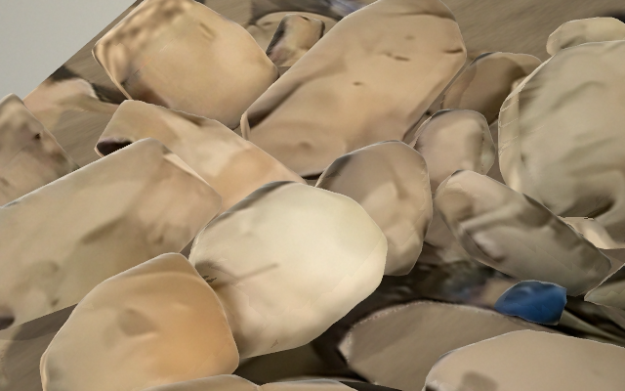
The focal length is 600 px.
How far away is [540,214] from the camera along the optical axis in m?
0.442

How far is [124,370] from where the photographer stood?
38.0cm

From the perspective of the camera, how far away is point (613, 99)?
445 mm

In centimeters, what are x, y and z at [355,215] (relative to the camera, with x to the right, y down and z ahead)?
(3.1, 1.4, 42.7)

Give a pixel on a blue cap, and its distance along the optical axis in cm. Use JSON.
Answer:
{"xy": [524, 295], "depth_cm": 42.0}

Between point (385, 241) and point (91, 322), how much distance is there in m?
0.208

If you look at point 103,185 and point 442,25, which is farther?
point 442,25

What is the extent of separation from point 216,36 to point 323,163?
245mm

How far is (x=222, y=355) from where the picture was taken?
0.378m

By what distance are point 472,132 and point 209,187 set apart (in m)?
0.235

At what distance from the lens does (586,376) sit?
35.8cm

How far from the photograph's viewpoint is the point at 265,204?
44.6 cm

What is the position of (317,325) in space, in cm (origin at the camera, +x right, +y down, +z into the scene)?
(0.4, 8.7, 40.7)

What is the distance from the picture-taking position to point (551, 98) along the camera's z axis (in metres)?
0.472

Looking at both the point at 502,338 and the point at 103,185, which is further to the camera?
the point at 103,185

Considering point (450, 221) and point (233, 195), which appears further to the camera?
point (233, 195)

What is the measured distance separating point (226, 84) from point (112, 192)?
234 millimetres

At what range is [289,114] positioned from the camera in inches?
23.02
